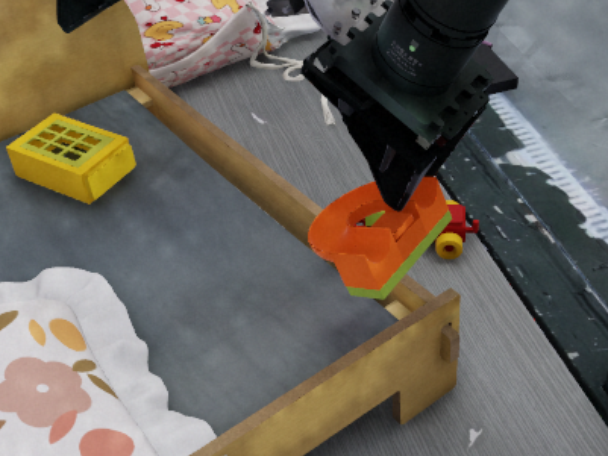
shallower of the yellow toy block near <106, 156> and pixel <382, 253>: pixel <382, 253>
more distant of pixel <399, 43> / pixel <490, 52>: pixel <490, 52>
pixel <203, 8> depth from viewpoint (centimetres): 108
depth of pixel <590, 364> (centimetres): 72
